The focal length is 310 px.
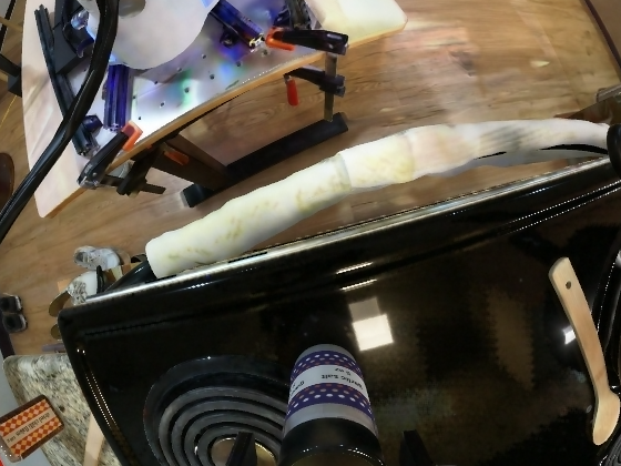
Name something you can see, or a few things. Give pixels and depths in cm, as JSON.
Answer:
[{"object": "dark shoe", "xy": [21, 322], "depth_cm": 111.2}, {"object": "spice bottle", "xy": [323, 391], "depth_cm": 13.5}, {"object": "cream cloth cylinder", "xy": [209, 233], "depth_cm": 26.4}, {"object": "whitish cloth cylinder", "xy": [394, 165], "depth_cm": 25.0}]

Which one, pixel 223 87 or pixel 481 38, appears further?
pixel 481 38

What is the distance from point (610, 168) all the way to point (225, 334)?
37.4 cm

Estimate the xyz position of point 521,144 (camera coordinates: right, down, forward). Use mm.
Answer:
(224, -93, 262)

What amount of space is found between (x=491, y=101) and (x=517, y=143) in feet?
3.642

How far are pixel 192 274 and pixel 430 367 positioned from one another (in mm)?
203

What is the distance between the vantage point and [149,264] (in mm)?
276

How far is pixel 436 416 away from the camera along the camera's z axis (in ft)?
0.664

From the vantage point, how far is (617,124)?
0.083 meters

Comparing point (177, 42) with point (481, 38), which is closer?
point (177, 42)

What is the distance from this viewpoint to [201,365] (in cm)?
20.1

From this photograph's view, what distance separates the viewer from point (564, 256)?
0.198 m

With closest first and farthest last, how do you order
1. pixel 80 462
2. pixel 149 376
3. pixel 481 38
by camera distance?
pixel 149 376, pixel 80 462, pixel 481 38

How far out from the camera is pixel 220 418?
0.192m

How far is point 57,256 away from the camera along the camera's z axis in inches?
44.79

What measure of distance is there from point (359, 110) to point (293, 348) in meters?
1.071

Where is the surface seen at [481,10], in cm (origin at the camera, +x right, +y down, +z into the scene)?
(85.6, -111.9, 107.9)

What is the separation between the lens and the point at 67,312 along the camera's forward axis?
20.2cm
